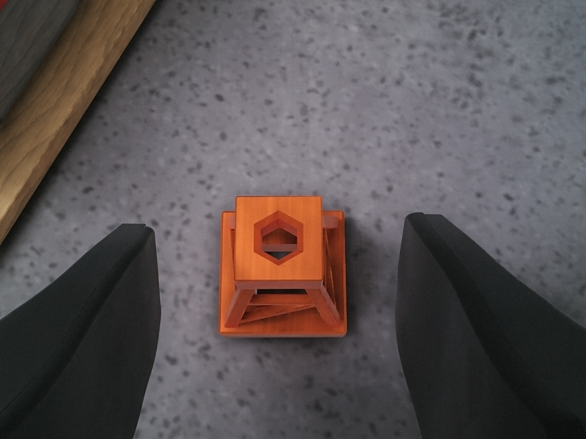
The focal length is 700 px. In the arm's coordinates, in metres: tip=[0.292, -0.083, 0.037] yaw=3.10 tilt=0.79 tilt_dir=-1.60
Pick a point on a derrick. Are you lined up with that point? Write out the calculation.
Derrick: pixel (313, 226)
Where the gripper would land if lowered vertically: (283, 268)
Error right in the picture ≈ 0.006 m
Error up in the picture ≈ 0.008 m
Picture right, in the arm's axes = (cos(yaw), sin(yaw)) = (cos(3.10), sin(3.10)) = (-0.999, 0.042)
Picture up, in the arm's axes = (-sin(yaw), cos(yaw)) = (-0.042, -0.999)
Move = error right × picture right + error up × picture up = 0.006 × (-0.999, 0.042) + 0.008 × (-0.042, -0.999) = (-0.006, -0.008) m
Target = tip + move = (0.292, -0.083) + (-0.006, -0.008) = (0.286, -0.091) m
Distance to move = √((-0.006)² + (-0.008)²) = 0.010 m
Lined up (within 0.02 m)? 0.010 < 0.02, so yes
